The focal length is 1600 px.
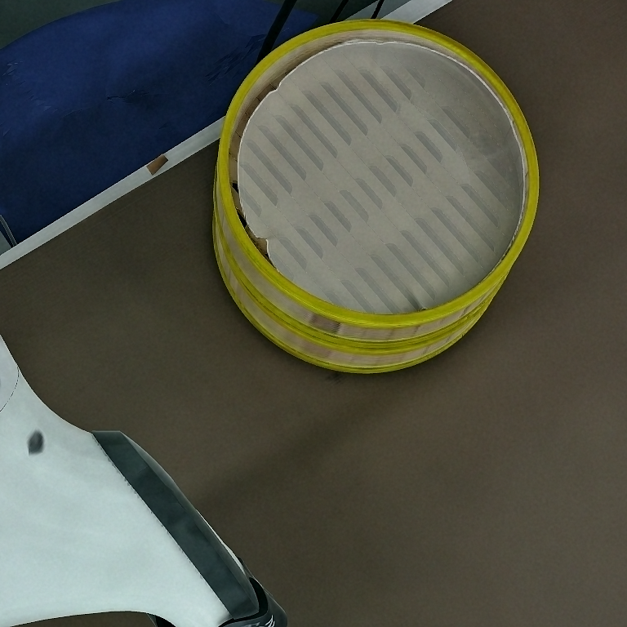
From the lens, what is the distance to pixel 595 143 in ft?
4.079

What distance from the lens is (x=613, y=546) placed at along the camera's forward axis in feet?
3.796

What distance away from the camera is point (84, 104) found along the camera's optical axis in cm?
198.9

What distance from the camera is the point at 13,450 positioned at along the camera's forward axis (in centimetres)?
59.6

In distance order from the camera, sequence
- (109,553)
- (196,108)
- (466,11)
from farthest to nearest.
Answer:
(196,108) → (466,11) → (109,553)

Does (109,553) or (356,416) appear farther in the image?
(356,416)

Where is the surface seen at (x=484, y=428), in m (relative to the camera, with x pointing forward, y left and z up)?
(1.172, -0.125, -0.084)

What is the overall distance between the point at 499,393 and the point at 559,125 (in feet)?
0.728

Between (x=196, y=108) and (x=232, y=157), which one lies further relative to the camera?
(x=196, y=108)

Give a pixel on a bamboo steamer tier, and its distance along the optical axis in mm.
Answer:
[407,354], 1142 mm

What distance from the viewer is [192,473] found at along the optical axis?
1.142m

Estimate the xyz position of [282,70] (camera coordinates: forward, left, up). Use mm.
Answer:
(1128, 22, 171)

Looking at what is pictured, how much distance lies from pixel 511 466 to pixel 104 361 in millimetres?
304

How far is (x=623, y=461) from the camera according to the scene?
3.855 ft

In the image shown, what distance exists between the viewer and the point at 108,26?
2.028 meters

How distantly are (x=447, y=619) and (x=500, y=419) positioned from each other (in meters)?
0.151

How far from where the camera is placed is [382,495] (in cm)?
115.1

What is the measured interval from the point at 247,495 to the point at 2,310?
22.3 centimetres
